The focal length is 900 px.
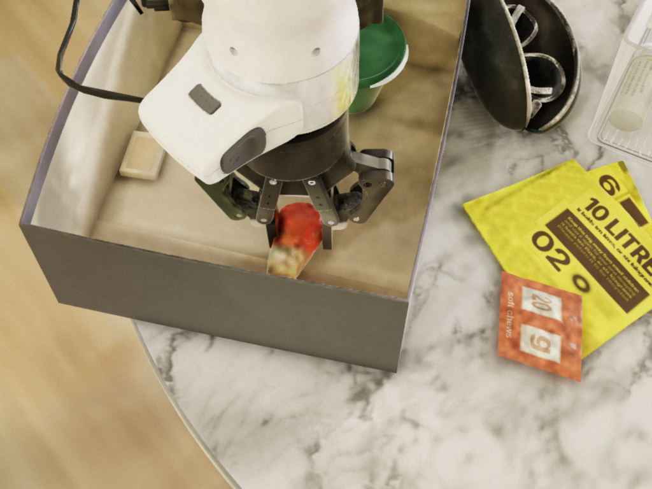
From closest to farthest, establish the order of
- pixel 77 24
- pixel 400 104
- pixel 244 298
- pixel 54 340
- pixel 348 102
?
1. pixel 348 102
2. pixel 244 298
3. pixel 400 104
4. pixel 54 340
5. pixel 77 24

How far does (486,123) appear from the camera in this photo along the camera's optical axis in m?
0.792

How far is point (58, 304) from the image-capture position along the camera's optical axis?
1506mm

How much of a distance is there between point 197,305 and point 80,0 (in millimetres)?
1414

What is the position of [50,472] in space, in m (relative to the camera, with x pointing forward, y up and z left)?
(1.358, -0.346, 0.418)

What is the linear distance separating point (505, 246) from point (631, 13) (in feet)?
0.998

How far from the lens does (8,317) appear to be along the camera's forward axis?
1.493 metres

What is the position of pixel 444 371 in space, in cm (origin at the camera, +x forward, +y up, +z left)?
(66.9, -9.5, -8.9)

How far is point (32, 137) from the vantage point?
5.541 feet

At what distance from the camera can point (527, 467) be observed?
2.071 feet

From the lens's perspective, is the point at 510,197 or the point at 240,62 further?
the point at 510,197

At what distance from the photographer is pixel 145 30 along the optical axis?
2.540 ft

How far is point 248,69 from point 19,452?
107.9cm

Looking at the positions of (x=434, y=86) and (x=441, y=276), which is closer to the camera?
(x=441, y=276)

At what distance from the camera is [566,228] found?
0.730 m

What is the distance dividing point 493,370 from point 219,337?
0.208 meters

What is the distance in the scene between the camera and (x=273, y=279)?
58.4cm

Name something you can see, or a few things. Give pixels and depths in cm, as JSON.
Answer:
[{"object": "small red packet", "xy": [549, 320], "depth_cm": 68.0}, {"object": "yellow package", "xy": [587, 210], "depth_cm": 73.9}, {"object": "matchbox", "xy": [147, 153], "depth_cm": 76.1}]
